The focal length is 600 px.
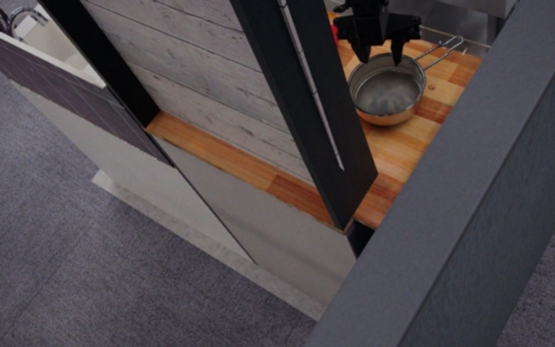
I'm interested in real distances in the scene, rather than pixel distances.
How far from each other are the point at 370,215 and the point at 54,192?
3.738ft

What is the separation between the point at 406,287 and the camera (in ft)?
1.34

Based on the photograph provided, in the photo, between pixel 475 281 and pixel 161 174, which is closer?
pixel 475 281

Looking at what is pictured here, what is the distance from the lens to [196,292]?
1342 millimetres

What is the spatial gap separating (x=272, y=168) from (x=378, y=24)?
9.12 inches

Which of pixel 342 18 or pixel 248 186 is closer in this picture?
pixel 342 18

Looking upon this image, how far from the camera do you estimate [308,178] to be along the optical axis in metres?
0.73

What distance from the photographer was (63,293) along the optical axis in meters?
1.43

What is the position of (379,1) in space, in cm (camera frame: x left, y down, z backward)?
(-10.7, -18.0, -62.4)

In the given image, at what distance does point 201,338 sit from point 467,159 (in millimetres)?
969

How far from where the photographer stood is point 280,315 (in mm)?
1264

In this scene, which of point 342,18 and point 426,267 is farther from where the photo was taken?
point 342,18

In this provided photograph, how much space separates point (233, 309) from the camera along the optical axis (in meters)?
1.30

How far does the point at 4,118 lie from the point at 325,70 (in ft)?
5.01

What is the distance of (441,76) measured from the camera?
0.77 metres

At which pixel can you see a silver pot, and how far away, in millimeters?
(381, 86), 788 millimeters

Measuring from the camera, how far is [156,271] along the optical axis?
4.580ft

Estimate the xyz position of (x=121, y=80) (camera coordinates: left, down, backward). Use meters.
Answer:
(0.207, -0.123, -0.787)
